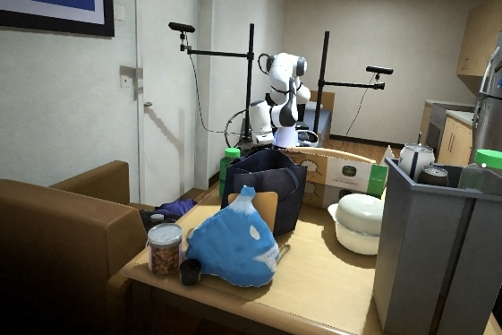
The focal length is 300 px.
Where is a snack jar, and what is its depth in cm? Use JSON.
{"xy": [170, 234], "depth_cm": 75.0}
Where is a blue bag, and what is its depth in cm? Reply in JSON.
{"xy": [232, 245], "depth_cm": 71.2}
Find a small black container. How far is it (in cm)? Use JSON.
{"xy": [193, 270], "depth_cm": 70.8}
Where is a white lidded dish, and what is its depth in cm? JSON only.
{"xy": [359, 210], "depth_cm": 88.2}
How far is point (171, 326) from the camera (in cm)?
111.2
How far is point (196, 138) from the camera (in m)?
2.89
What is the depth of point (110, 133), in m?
1.68
